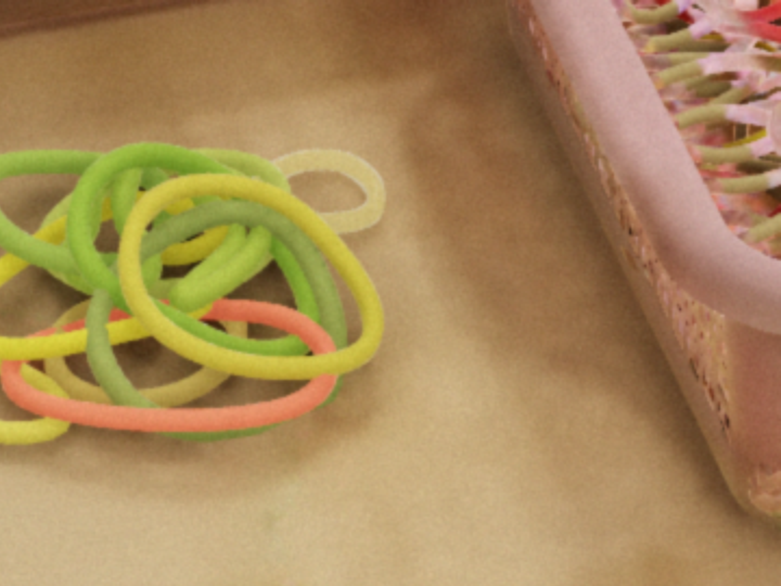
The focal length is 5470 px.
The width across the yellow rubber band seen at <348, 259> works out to 3.6 cm.
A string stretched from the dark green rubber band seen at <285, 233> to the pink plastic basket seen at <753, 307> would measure 9.1 cm.
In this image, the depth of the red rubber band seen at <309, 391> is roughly 70.3 cm.
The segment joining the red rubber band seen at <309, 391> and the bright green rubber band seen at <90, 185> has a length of 4.5 cm.
